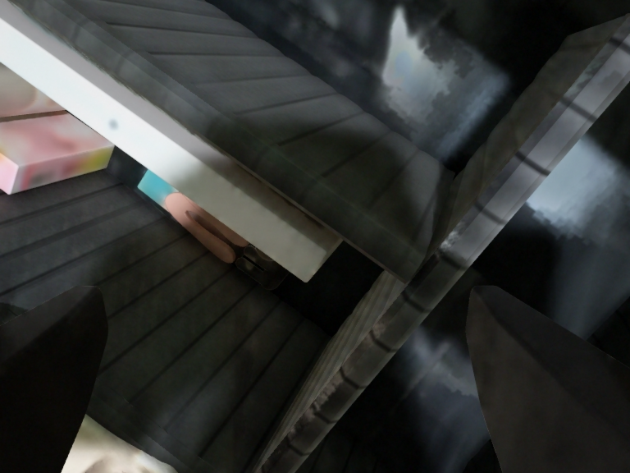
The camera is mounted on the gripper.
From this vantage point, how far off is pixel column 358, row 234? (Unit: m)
0.156 meters.
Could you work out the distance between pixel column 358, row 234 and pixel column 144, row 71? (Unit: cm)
7.3 centimeters.
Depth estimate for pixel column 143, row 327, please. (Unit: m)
0.242 meters.
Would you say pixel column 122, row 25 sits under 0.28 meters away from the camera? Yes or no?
Yes.
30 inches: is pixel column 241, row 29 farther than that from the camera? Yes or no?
No.
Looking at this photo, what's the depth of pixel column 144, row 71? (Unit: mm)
160 millimeters.
